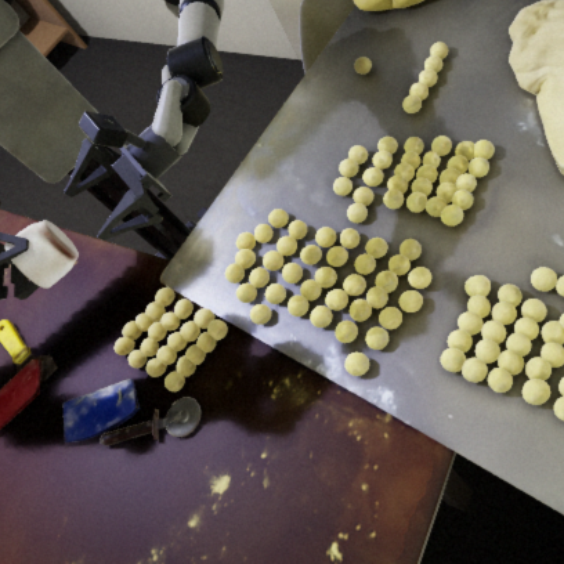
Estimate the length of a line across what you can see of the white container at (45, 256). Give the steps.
Actual size ~ 7.6 cm
Endpoints: (20, 230), (64, 275)
Size in pixels = sqrt((64 - 20)**2 + (275 - 230)**2) = 63 px
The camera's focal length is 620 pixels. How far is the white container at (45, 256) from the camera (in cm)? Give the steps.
Depth = focal length * actual size / size in pixels = 620 * 7.6 / 63 = 74.8 cm
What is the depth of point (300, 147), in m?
1.139
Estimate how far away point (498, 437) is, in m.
0.788
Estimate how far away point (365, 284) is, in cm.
94.3
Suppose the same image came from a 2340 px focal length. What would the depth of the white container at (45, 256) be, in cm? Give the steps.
Depth = focal length * actual size / size in pixels = 2340 * 7.6 / 63 = 282.3 cm
